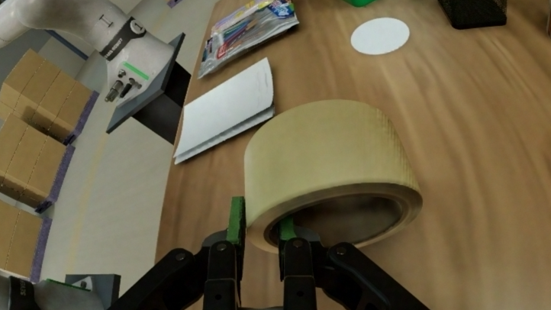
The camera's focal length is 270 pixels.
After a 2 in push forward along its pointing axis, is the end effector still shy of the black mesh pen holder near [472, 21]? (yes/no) Yes
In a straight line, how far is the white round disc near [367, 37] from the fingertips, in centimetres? 25.2 cm
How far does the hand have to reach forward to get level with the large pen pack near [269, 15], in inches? 13.1 in
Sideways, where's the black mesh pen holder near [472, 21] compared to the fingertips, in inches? Right 9.2 in
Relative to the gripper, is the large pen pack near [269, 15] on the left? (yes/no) No
